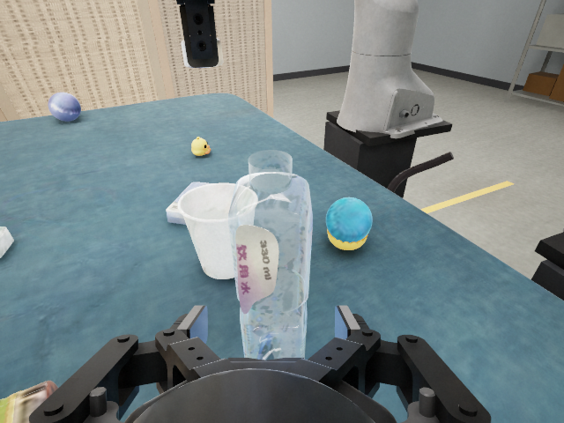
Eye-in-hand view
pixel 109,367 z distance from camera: 13 cm
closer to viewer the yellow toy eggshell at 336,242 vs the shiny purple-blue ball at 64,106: the yellow toy eggshell
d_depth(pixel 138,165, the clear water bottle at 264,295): 36 cm
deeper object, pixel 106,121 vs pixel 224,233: pixel 106,121
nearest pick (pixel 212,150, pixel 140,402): pixel 140,402
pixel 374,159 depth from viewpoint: 68 cm
